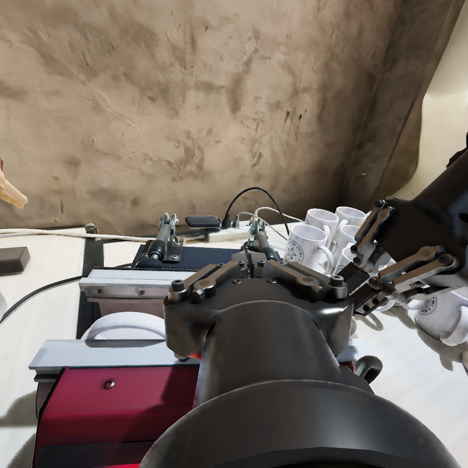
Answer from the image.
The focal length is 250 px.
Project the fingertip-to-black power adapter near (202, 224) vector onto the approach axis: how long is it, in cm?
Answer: 40.5 centimetres.
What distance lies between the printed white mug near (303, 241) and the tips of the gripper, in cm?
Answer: 33.4 centimetres.
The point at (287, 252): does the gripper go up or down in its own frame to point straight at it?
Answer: Down.
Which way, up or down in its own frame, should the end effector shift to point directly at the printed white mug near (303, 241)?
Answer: Down.
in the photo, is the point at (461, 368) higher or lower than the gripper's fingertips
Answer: Lower.
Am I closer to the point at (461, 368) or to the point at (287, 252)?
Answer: The point at (287, 252).
